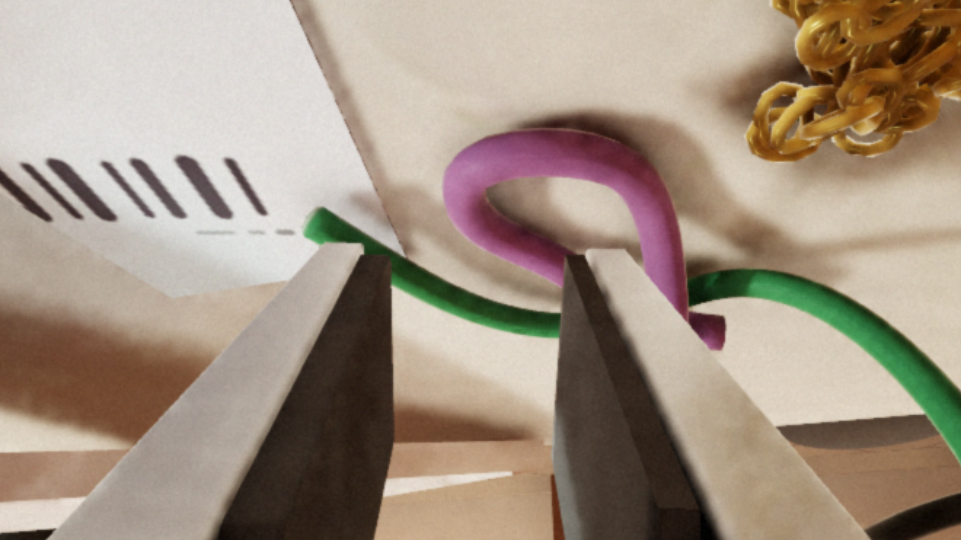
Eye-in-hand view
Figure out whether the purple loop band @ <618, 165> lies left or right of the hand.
Looks like right.
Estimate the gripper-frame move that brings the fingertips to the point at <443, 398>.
Travel 0.3 in left, 2.3 in down and 3.4 in forward.
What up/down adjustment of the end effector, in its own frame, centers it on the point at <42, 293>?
The up/down offset of the point at <42, 293> from the tool axis, in gripper coordinates, is 0.6 in down.
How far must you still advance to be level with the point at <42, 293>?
About 2.2 in along the axis.
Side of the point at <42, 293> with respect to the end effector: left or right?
Pretty sure it's left.
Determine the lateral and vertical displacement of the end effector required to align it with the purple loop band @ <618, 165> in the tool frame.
To center the purple loop band @ <618, 165> on the tool axis, the gripper moves 0.7 in right and 0.6 in up.
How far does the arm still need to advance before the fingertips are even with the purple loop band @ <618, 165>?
0.8 in.
